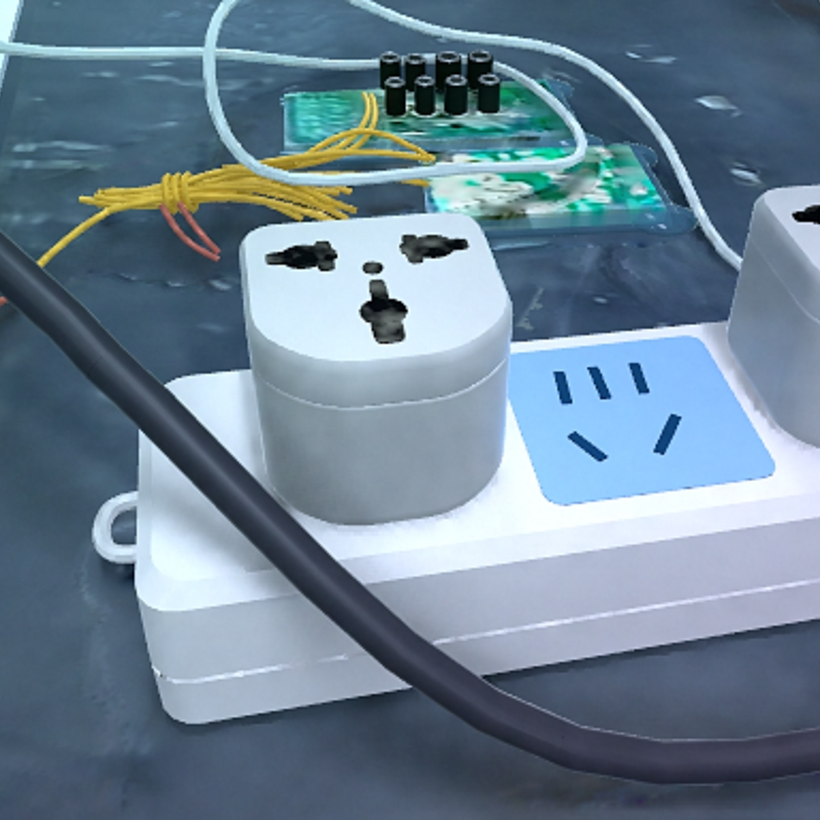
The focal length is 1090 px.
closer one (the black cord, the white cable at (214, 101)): black cord
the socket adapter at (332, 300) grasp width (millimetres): 35
